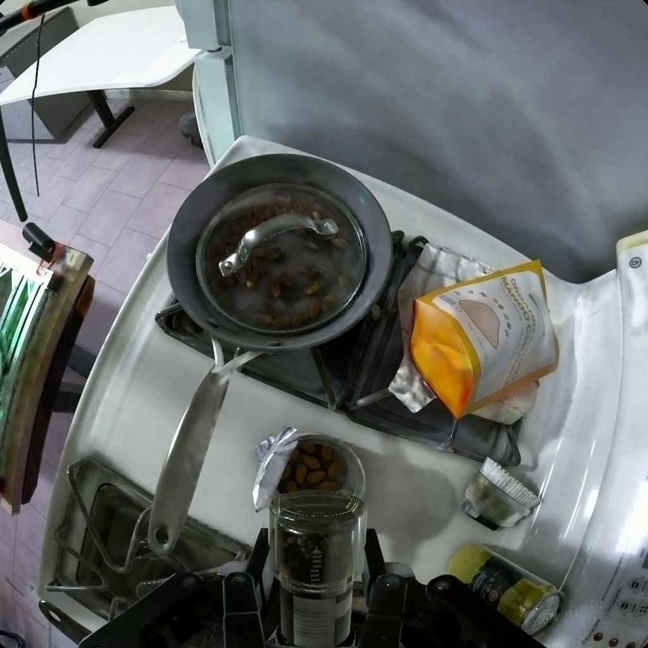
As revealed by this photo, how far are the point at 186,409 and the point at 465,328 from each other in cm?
21.4

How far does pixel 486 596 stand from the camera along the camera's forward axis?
0.185 meters

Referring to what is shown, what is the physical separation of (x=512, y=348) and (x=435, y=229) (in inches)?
8.12

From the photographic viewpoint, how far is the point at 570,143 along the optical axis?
22.2 cm

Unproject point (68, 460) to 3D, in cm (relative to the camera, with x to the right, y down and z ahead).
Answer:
(-29.3, 15.6, 25.0)

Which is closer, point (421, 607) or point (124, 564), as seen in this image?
point (421, 607)

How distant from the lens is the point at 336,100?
1.033ft

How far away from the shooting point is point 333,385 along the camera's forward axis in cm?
33.3

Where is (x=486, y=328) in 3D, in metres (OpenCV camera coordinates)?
(0.128, 0.004, 0.226)

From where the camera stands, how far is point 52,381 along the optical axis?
48.5 cm

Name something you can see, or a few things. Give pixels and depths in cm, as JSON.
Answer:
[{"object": "grey frying pan", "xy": [170, 490], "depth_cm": 17.3}, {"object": "open can", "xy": [276, 457], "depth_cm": 23.1}, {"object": "clear glass lid", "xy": [279, 286], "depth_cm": 27.5}, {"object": "grate", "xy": [323, 373], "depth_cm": 28.1}, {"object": "spice jar", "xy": [302, 551], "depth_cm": 10.1}]

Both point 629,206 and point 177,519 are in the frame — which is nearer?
point 177,519

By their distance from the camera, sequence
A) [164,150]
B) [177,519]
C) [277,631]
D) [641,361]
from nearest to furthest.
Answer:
[277,631] → [177,519] → [641,361] → [164,150]

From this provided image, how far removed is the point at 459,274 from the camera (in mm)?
314

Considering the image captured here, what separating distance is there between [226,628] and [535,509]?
0.390 metres

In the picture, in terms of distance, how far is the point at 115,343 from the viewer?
0.969 feet

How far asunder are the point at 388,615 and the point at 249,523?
25.0 cm

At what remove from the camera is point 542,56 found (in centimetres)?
15.9
